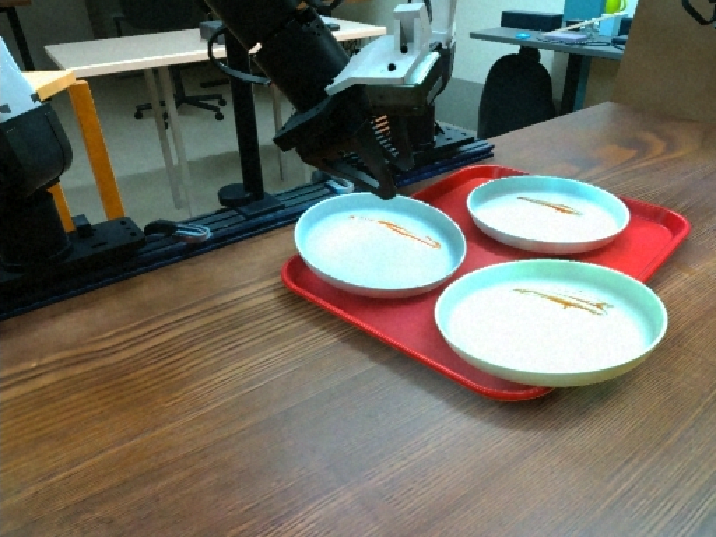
Question: In three-dimensional space, how far apart are the surface at (x=224, y=253) and the plate @ (x=536, y=207)? (in mm) Just the number.
Answer: 392

Question: In three-dimensional space, how far apart are the surface at (x=315, y=116) and the surface at (x=235, y=217)? (in mm) Just the number.
Answer: 313

Question: In three-dimensional space, how far apart are the surface at (x=34, y=533) and the surface at (x=708, y=360)? (in mm) Just the number.
Answer: 514

Question: In three-dimensional space, how far apart are the surface at (x=376, y=102) and the surface at (x=409, y=297)? (in mm) Just the number.
Answer: 223

Question: How far away from the viewer does the plate @ (x=536, y=207) sit? (in mm) Just the number.
Answer: 691

Question: What's the distance to the surface at (x=708, y=360) from the camera position? (in mm) Just the number.
Answer: 452

